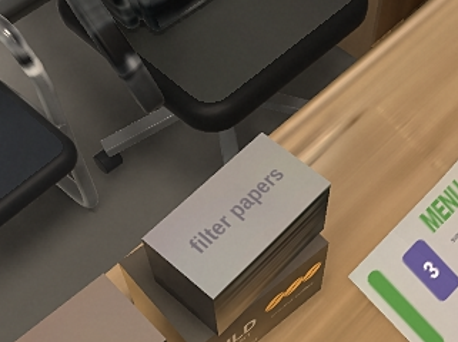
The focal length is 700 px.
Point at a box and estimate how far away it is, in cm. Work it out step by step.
Position in the image: (221, 264)
Endpoints: (171, 296), (302, 162)
Size in pixels = √((302 - 171)² + (296 - 162)²) = 187 px
Actual size ≈ 14.8 cm
Depth = focal length × actual size / size in pixels = 700 × 14.8 / 187 = 55.4 cm
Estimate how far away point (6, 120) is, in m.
1.259
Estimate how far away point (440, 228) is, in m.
0.732
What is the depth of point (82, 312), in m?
0.507
